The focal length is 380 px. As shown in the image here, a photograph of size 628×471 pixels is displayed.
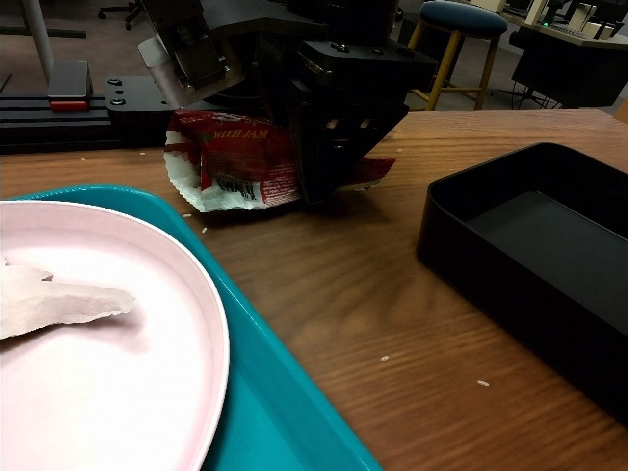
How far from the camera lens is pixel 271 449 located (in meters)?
0.139

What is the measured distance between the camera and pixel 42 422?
13.2 centimetres

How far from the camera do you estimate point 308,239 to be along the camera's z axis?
0.798 feet

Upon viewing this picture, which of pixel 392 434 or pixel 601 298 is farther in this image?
pixel 601 298

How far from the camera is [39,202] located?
0.188 m

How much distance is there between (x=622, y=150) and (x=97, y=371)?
1.905 feet

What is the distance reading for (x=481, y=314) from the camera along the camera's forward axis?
21.6 cm

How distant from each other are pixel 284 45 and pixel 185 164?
0.100 m

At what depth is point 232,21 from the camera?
6.37 inches

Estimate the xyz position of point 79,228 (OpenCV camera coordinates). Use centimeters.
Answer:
(-12.0, -0.3, 19.5)

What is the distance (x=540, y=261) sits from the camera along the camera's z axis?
0.257 metres

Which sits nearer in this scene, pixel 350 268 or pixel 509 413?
pixel 509 413

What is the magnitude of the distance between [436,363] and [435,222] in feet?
0.252

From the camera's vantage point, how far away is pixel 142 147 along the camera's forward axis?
0.298 meters

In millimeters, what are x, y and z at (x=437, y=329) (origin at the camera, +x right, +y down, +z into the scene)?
(66, 50, 202)

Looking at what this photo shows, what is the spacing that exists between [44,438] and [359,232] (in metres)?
0.191

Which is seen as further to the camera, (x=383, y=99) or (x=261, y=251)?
(x=261, y=251)
